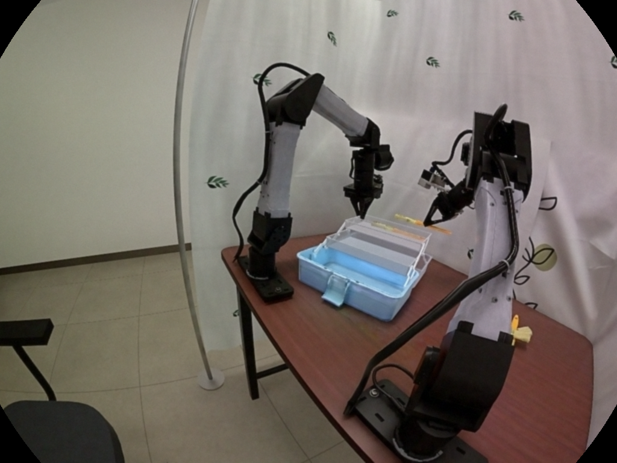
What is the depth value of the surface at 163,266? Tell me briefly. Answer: It's about 194.2cm away.
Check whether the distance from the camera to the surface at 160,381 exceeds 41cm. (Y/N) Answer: Y
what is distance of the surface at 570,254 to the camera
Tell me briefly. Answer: Maybe 35.5cm.
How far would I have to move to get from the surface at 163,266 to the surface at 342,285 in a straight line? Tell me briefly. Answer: Best guess: 202.7cm.
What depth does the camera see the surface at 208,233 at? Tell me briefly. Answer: Depth: 68.9cm.
